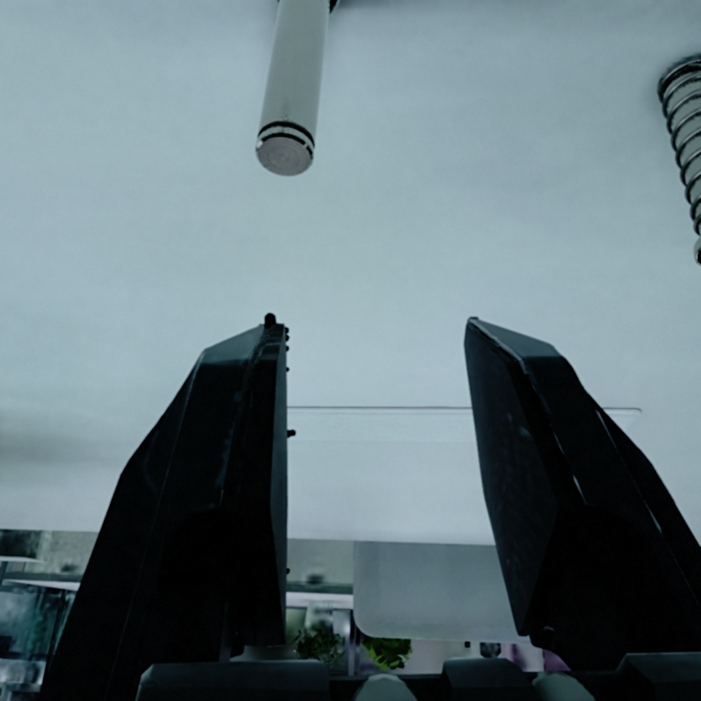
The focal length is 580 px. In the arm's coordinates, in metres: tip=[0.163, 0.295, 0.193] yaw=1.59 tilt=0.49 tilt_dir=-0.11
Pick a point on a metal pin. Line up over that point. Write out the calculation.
Metal pin: pixel (288, 105)
Spot straight below the gripper: (383, 13)
Offset right in the picture ≈ -0.020 m
Offset up in the picture ≈ 0.012 m (as if seen from straight overhead; perspective puts the point's pixel below the landing spot)
Picture right, in the arm's axes = (cos(yaw), sin(yaw)) = (cos(1.59), sin(1.59)) = (-0.019, 1.000)
Picture up, in the arm's axes = (-sin(yaw), cos(yaw)) = (-1.000, -0.019)
Move = offset right · picture right + offset up · picture up = -0.020 · (-0.019, 1.000) + 0.012 · (-1.000, -0.019) = (-0.012, -0.020) m
Goal = tip + move = (0.163, 0.295) + (-0.012, -0.020) = (0.151, 0.275) m
Length of the move = √((-0.012)² + (-0.020)²) = 0.023 m
Lined up before the move (within 0.02 m)? 0.023 ≥ 0.02, so no
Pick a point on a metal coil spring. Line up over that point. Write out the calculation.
Metal coil spring: pixel (689, 77)
Spot straight below the gripper: (383, 13)
Offset right in the picture ≈ 0.082 m
Offset up in the picture ≈ -0.008 m
Picture right, in the arm's axes = (cos(yaw), sin(yaw)) = (cos(1.59), sin(1.59)) = (-0.019, 1.000)
Picture up, in the arm's axes = (-sin(yaw), cos(yaw)) = (-1.000, -0.019)
Move = offset right · picture right + offset up · picture up = 0.082 · (-0.019, 1.000) + (-0.008) · (-1.000, -0.019) = (0.006, 0.082) m
Goal = tip + move = (0.163, 0.295) + (0.006, 0.082) = (0.169, 0.377) m
Length of the move = √(0.006² + 0.082²) = 0.082 m
Lined up before the move (within 0.02 m)? 0.082 ≥ 0.02, so no
